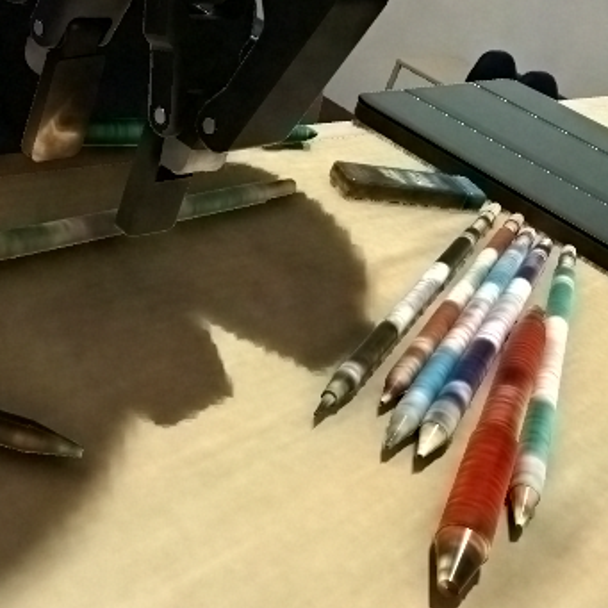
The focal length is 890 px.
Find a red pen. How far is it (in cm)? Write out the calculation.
Pixel: (507, 402)
Edges: (467, 443), (516, 458)
Size in pixels = sqrt((516 - 467)**2 + (458 - 443)**2) = 51 px
Real size ~ 1.4 cm
Distance = focal length * real size / size in pixels = 890 * 1.4 / 51 = 24.4 cm
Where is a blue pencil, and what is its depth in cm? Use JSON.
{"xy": [482, 307], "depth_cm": 31.7}
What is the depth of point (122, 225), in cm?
27.4
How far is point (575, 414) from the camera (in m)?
0.291
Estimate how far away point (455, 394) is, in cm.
26.3
